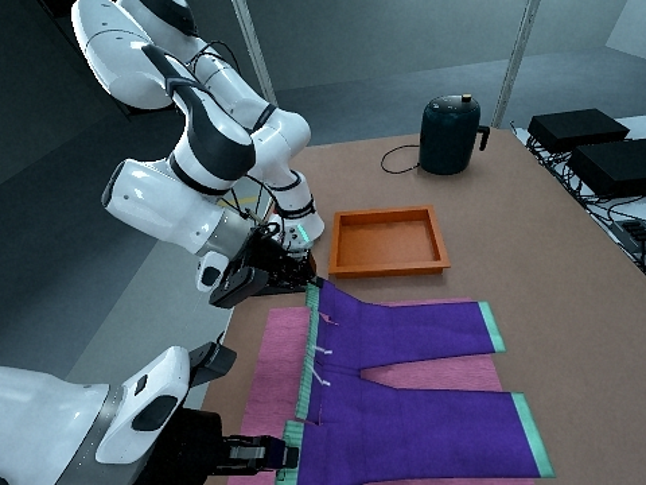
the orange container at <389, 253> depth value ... 82.2 centimeters
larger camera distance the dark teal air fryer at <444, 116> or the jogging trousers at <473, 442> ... the dark teal air fryer
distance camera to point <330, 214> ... 102.5 centimeters
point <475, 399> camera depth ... 44.7 centimeters
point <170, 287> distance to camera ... 199.7 centimeters
